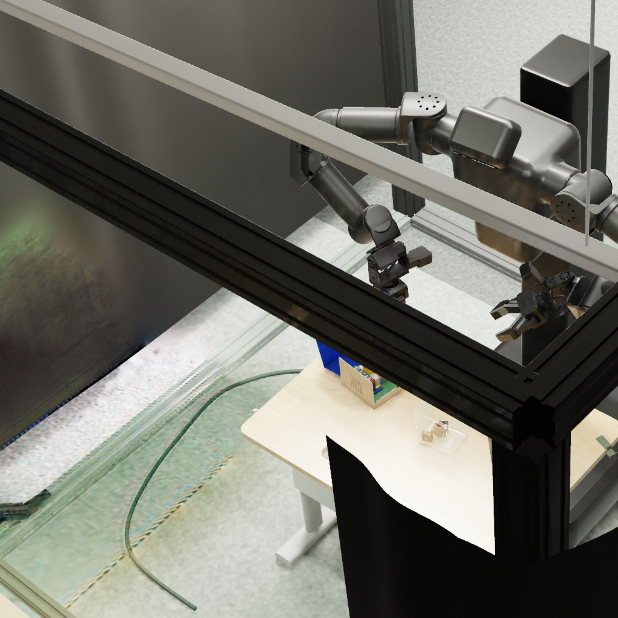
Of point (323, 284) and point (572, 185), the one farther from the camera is point (572, 185).
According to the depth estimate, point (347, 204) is 4.16 m from the camera.
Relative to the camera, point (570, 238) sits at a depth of 2.59 m.
